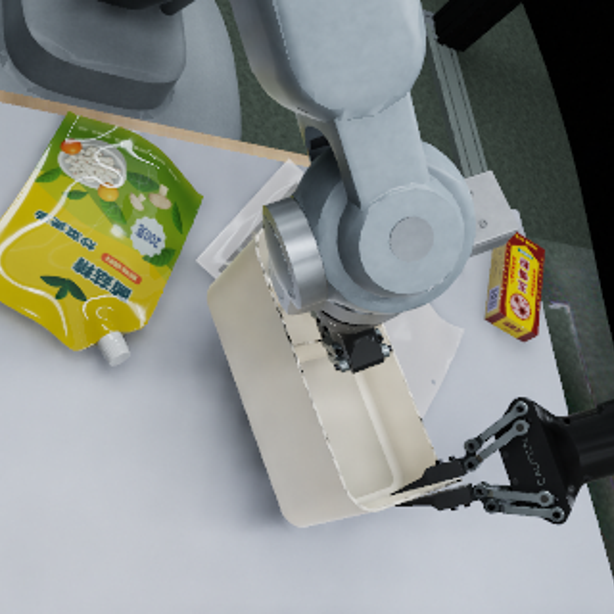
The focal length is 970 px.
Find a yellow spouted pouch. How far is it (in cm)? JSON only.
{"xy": [75, 227], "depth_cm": 81.1}
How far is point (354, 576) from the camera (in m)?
0.843
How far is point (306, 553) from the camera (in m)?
0.827
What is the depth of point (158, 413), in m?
0.805
